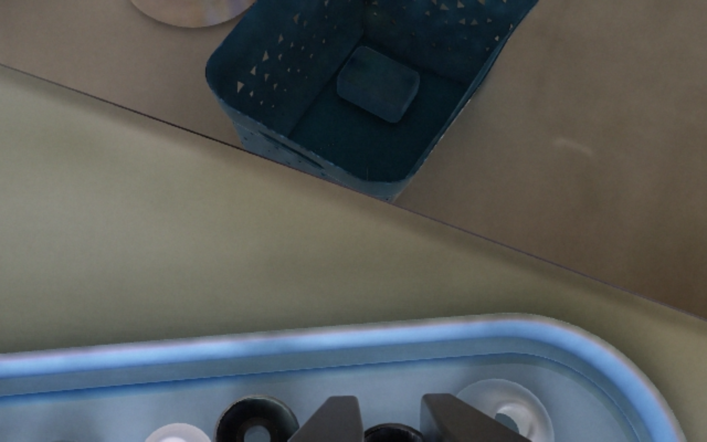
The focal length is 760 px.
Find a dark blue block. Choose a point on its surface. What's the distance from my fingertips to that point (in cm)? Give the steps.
Where the fingertips would meet: pixel (387, 431), depth: about 11.0 cm
Dark blue block: pixel (363, 80), depth: about 102.4 cm
Forward = object depth - fingertip depth = 102.4 - 11.0 = 91.4 cm
Right of the fingertips: about 0.9 cm
Down from the fingertips: about -21.9 cm
Distance = sqrt(forward^2 + right^2 + down^2) = sqrt(91.4^2 + 0.9^2 + (-21.9)^2) = 94.0 cm
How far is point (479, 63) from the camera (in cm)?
105.3
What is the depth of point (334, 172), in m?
0.794
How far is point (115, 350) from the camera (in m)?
0.131
